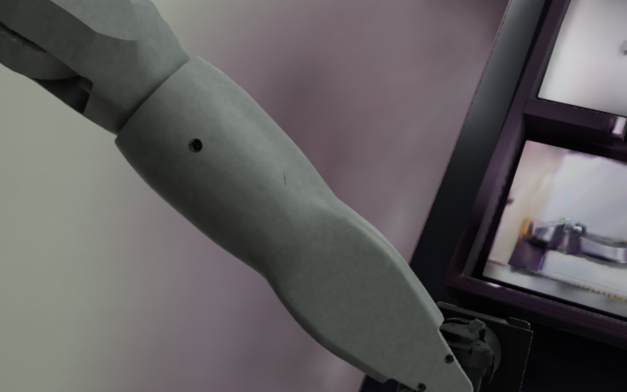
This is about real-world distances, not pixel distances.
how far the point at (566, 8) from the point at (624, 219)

approx. 253 millimeters

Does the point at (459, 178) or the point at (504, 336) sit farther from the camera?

the point at (459, 178)

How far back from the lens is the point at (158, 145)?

approx. 684 millimeters

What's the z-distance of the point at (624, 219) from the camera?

approx. 918 millimeters

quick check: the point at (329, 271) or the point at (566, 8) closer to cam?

the point at (329, 271)

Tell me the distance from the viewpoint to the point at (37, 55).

approx. 684 millimeters

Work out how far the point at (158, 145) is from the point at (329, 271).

approx. 158 millimeters

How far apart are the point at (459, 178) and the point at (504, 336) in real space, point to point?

approx. 245 millimeters

